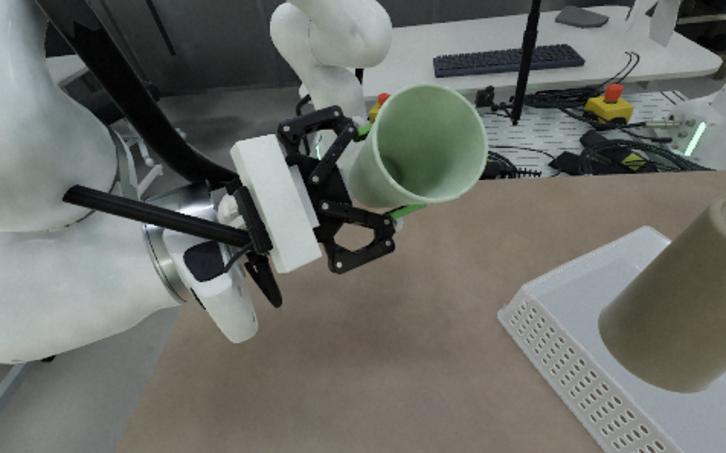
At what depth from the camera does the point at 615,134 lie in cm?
90.9

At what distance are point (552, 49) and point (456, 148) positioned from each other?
109.4 centimetres

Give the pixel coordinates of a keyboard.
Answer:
(496, 60)

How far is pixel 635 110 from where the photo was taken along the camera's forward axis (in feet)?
3.188

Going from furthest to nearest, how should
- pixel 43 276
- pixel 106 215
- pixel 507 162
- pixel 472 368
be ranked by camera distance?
pixel 507 162 > pixel 472 368 > pixel 106 215 > pixel 43 276

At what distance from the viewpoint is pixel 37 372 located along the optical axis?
4.645 ft

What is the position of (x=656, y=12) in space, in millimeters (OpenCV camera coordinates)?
(938, -689, 1088)

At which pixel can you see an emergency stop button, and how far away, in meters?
(619, 115), 0.889 meters

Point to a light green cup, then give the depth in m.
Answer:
(426, 147), 0.327 m

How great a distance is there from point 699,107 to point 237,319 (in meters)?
1.015

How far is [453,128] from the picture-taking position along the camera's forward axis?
280mm

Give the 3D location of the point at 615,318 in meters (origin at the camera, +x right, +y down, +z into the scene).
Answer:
(0.226, 0.080, 0.323)

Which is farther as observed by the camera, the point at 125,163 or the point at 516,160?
the point at 516,160

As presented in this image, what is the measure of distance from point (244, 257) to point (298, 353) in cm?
22.0

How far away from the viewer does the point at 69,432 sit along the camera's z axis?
125.3 cm

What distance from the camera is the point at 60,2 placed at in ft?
0.501

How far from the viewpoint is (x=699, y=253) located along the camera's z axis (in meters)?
0.238

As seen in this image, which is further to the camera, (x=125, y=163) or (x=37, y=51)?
(x=125, y=163)

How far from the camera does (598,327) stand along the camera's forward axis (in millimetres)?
348

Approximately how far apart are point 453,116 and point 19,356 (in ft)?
1.131
